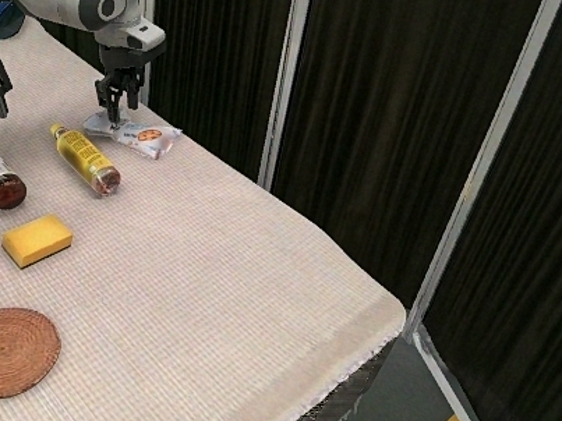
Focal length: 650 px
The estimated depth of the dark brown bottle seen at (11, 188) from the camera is 43.2 in.
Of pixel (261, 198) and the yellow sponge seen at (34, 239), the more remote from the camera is pixel (261, 198).
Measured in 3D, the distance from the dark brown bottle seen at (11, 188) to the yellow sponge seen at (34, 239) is 4.6 in.
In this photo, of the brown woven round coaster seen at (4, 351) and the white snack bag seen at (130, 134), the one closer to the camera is the brown woven round coaster.
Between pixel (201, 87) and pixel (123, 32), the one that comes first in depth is pixel (123, 32).
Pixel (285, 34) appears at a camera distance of 65.3 in.
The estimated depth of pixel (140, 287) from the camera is 40.8 in.
